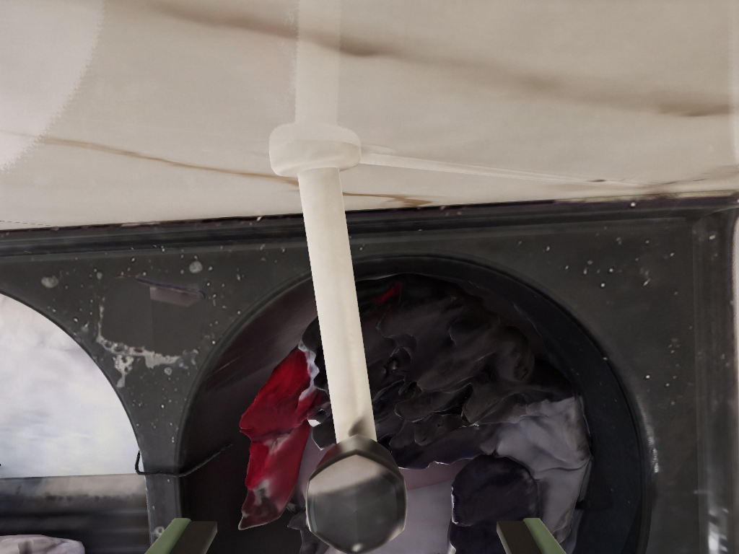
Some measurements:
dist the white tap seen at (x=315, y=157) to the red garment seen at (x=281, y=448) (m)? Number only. 0.436
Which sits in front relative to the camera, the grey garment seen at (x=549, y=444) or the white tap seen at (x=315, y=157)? white tap
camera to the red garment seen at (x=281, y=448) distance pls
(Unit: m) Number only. 0.521
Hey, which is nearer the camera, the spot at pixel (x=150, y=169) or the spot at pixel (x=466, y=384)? spot at pixel (x=150, y=169)
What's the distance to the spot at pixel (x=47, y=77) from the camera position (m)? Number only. 0.100
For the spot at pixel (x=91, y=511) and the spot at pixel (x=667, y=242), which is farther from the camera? spot at pixel (x=91, y=511)
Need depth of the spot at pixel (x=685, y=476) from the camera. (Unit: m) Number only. 0.442
